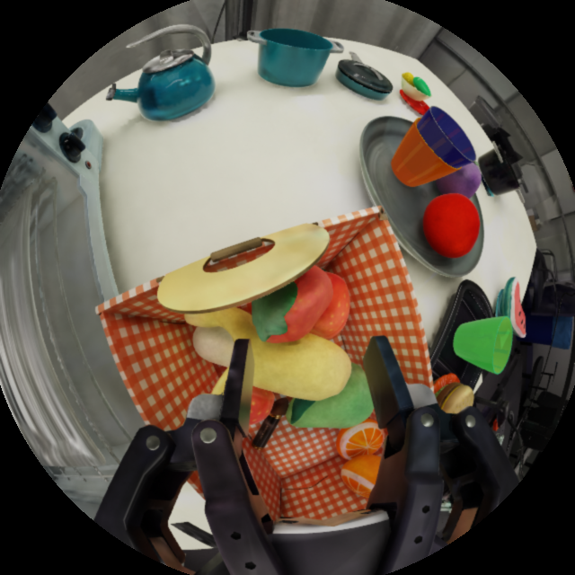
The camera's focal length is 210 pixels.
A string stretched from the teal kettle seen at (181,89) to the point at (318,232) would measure 27 cm.
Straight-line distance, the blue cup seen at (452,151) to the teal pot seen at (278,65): 26 cm.
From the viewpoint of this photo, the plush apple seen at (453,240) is 18 cm away.
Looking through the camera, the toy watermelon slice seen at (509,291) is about 24 cm away.
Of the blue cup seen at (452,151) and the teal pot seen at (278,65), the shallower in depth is the blue cup.
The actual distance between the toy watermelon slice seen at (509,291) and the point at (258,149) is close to 49 cm.
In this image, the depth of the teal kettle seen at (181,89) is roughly 15 cm.
